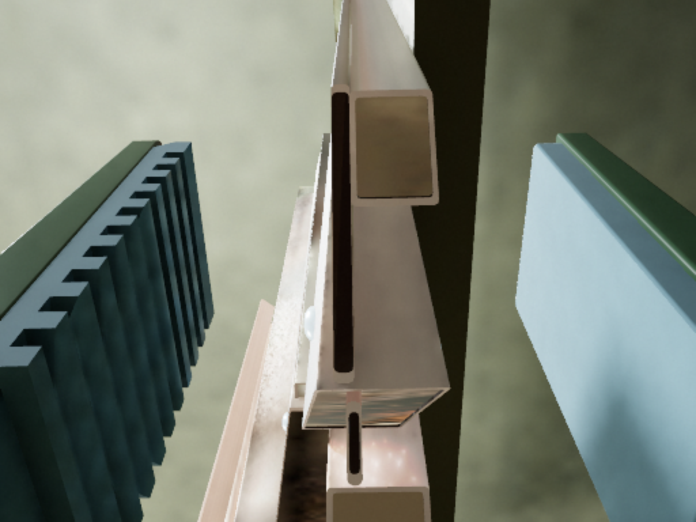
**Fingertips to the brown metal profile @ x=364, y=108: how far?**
4 centimetres, roughly.

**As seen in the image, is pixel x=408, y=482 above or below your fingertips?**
Pixel x=408, y=482 appears below the fingertips in the image.

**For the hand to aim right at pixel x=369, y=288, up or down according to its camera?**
It has to go down to point at pixel x=369, y=288.

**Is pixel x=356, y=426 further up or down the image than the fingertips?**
Pixel x=356, y=426 is further down in the image.

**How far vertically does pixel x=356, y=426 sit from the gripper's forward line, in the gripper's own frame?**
Offset is 4 centimetres down.

